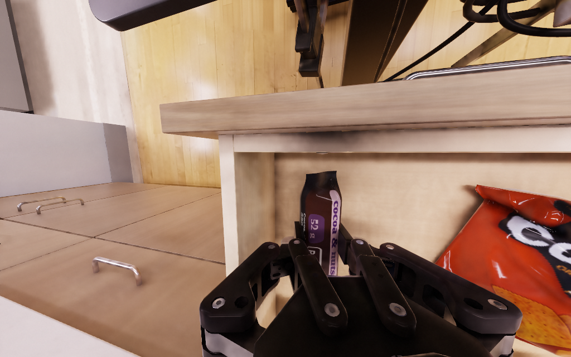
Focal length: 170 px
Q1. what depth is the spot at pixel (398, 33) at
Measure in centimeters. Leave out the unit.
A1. 28.6

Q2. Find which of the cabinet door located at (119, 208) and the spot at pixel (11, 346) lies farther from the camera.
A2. cabinet door located at (119, 208)

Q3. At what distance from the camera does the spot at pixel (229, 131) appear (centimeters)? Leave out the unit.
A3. 10.3

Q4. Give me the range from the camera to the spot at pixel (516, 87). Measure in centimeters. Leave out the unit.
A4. 6.4

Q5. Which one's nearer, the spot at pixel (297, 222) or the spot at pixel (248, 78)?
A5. spot at pixel (297, 222)

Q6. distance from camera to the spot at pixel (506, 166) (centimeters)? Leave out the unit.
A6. 14.9

